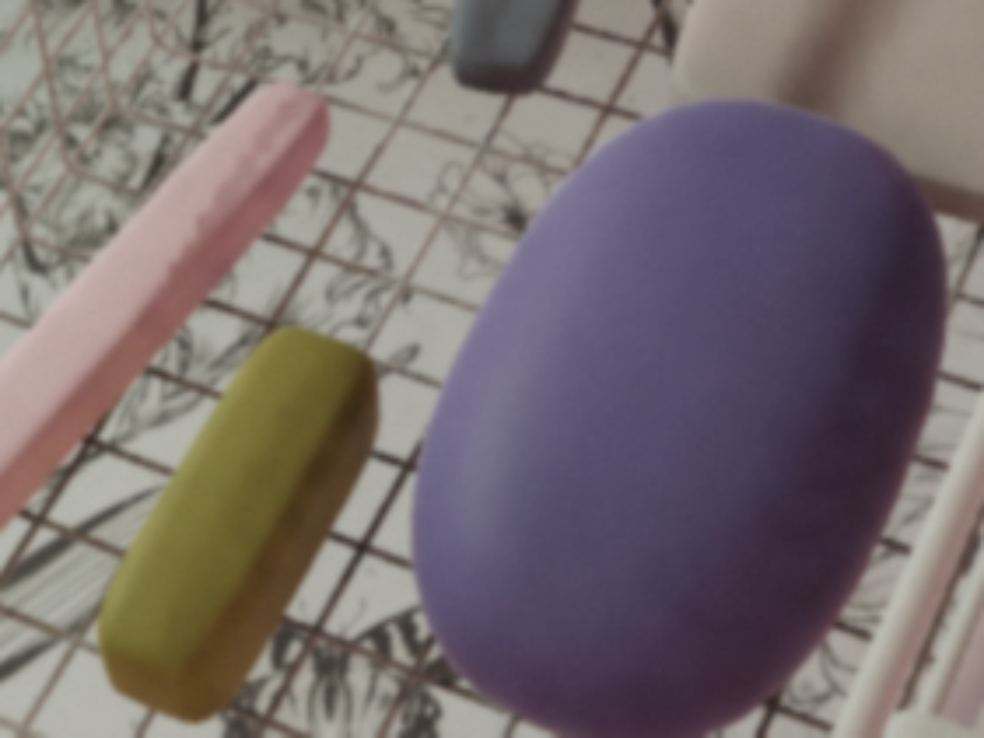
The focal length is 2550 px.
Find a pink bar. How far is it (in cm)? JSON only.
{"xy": [278, 138], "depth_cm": 34.1}
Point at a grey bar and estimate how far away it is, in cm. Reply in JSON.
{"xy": [509, 36], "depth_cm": 34.8}
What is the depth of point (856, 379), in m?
0.278
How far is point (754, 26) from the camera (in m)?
0.345
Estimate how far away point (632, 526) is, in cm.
26.7
